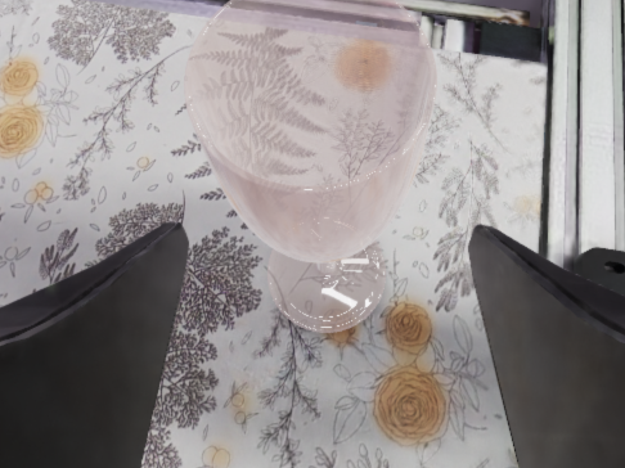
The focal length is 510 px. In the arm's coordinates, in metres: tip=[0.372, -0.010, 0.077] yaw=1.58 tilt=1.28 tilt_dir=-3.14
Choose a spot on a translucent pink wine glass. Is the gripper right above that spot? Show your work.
Translucent pink wine glass: pixel (344, 144)
Where the gripper would land: (329, 253)
Gap right in the image ≈ 0.005 m
Gap up in the image ≈ 0.036 m
Image right, in the arm's axes = (cos(yaw), sin(yaw)) = (cos(1.58), sin(1.58)) = (-0.009, 1.000)
Image up, in the arm's axes = (-sin(yaw), cos(yaw)) = (-1.000, -0.009)
Move = gap right × image right + gap up × image up = 0.005 × (-0.009, 1.000) + 0.036 × (-1.000, -0.009) = (-0.036, 0.005) m
Target = tip + move = (0.372, -0.010) + (-0.036, 0.005) = (0.336, -0.005) m
Length of the move = √((-0.036)² + 0.005²) = 0.036 m
Lined up (within 0.02 m)? 0.036 ≥ 0.02, so no
